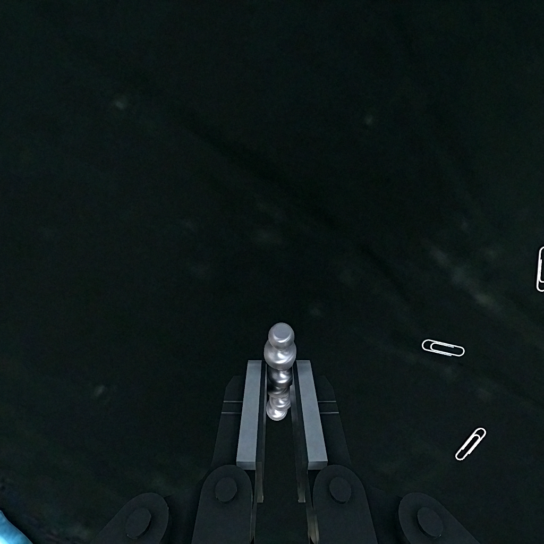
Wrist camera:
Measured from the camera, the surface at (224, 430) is 0.085 m away.
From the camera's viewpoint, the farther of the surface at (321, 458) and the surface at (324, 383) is the surface at (324, 383).
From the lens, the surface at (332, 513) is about 0.063 m away.
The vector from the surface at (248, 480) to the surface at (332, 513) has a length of 0.020 m.
